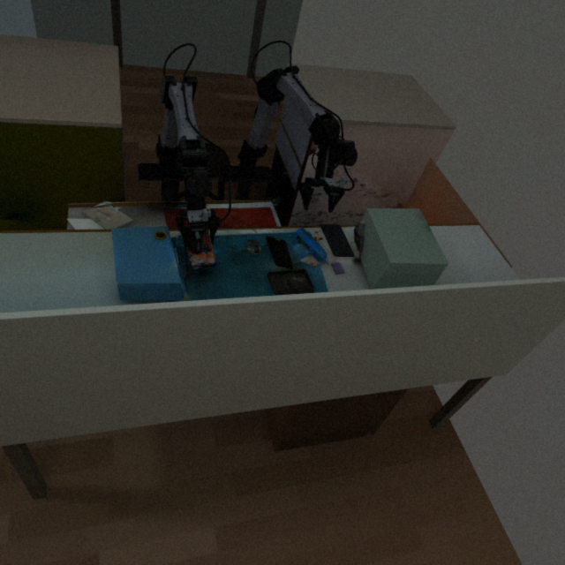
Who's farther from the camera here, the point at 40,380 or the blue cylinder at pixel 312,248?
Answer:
The blue cylinder at pixel 312,248
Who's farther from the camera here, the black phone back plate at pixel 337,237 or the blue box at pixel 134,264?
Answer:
The black phone back plate
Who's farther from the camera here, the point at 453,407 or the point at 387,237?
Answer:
The point at 453,407
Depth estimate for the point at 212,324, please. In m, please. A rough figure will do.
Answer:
1.0 meters
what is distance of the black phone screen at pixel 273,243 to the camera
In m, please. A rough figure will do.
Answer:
1.5 meters
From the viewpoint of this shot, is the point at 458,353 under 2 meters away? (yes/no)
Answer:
Yes
